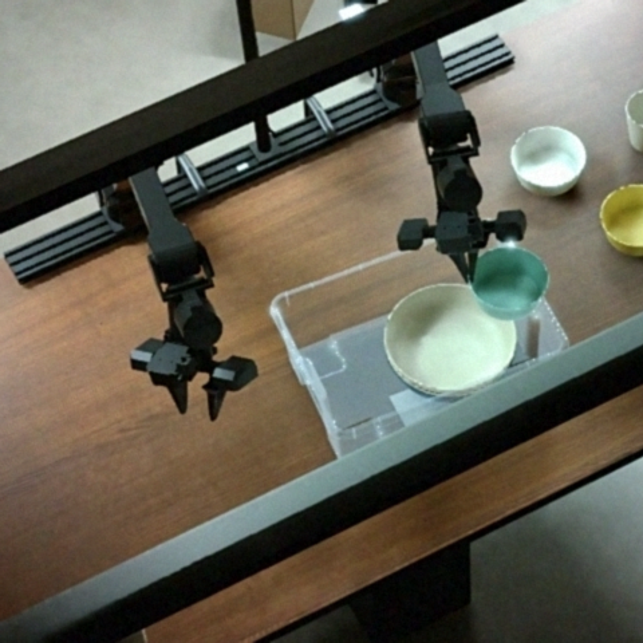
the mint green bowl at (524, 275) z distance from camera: 429 centimetres.
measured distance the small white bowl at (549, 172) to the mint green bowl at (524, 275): 36 centimetres.
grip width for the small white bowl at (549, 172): 12 centimetres.
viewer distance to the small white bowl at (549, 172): 461 centimetres.
